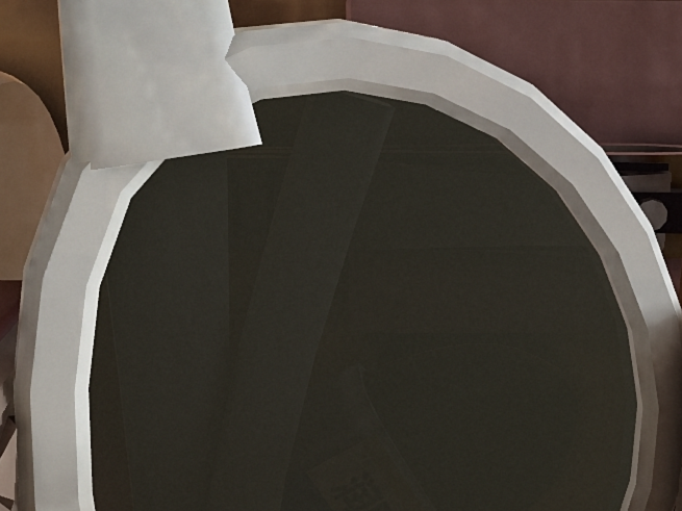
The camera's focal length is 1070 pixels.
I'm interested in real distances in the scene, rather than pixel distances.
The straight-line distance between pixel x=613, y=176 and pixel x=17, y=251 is 67 mm.
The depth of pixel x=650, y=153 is 110 mm.
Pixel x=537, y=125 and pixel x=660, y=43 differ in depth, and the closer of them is pixel x=537, y=125.
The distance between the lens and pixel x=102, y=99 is 53 mm.
